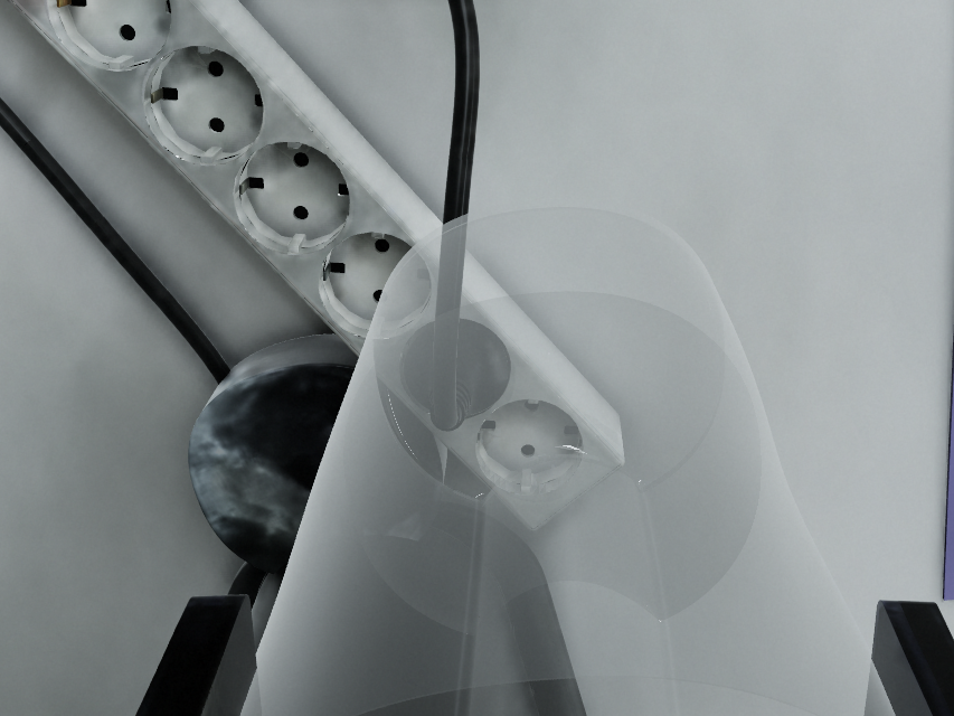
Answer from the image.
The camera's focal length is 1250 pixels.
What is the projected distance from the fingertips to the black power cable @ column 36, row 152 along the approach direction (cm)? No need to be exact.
Around 29 cm forward.

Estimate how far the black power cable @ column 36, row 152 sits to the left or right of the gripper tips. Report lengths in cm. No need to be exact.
19 cm left, roughly.

